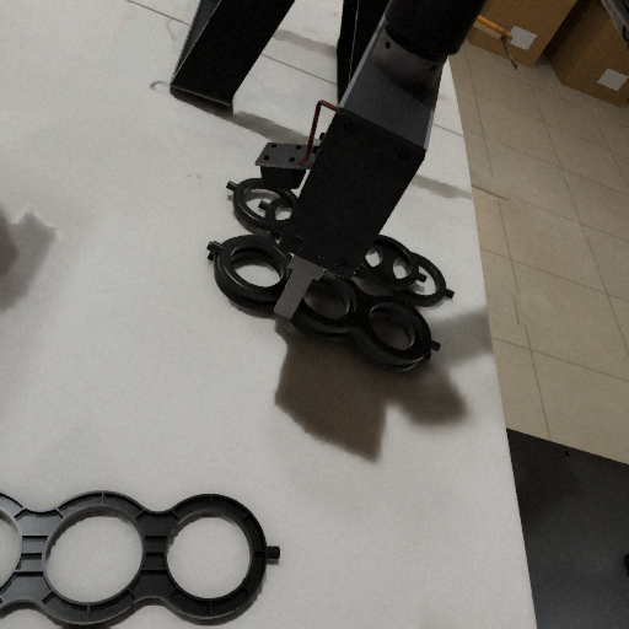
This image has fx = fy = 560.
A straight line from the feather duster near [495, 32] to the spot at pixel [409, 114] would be 0.868 meters long.
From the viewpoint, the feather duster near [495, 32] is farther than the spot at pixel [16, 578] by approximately 0.730 meters.
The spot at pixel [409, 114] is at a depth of 0.265 meters.
